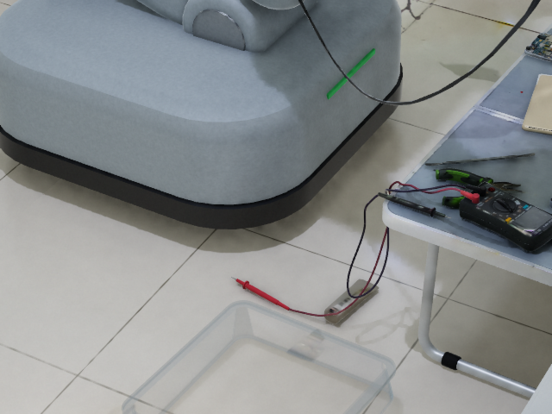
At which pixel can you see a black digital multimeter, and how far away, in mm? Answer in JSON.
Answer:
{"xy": [510, 217], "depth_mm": 2162}

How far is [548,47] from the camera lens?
2557 mm

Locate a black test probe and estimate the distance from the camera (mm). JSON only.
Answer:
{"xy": [430, 212], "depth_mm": 2208}

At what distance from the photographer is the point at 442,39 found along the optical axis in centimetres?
309.5

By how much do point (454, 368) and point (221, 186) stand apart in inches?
18.25

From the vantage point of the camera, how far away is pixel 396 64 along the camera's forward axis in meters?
2.757

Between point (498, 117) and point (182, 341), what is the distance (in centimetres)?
58.0

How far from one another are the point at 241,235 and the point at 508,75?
0.500m

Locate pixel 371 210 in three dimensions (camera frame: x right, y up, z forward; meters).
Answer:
(0.158, -0.005, 2.666)

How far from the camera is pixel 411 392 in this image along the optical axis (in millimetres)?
2318

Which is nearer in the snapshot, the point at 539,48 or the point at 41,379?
the point at 41,379

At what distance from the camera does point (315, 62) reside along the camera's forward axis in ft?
8.359

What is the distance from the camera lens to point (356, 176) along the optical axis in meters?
2.742

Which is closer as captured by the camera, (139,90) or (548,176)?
(548,176)

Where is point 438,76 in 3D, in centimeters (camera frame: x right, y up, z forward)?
(30.2, 24.3, 298.9)

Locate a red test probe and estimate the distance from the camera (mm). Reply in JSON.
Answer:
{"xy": [260, 293], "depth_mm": 2486}

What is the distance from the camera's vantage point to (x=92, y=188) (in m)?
2.629

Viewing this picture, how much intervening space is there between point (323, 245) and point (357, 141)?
208 mm

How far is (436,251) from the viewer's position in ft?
7.474
